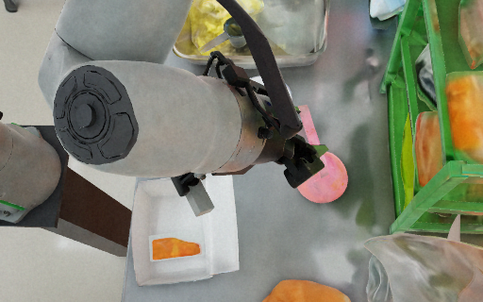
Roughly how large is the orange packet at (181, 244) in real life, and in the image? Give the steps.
Physical size ≈ 9.8 cm
Edges: (149, 248), (203, 242)
Apparent size = √((203 − 149)² + (248 − 242)²) = 54 px
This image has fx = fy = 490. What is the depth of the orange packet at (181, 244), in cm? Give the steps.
Depth = focal length × physical size / apparent size = 490 × 9.8 / 54 = 88.9 cm
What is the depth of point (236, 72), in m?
0.428
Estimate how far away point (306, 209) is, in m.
0.866
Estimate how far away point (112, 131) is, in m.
0.323
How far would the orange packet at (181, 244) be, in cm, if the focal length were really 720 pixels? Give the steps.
Depth = focal length × physical size / apparent size = 720 × 9.8 / 54 = 130.7 cm
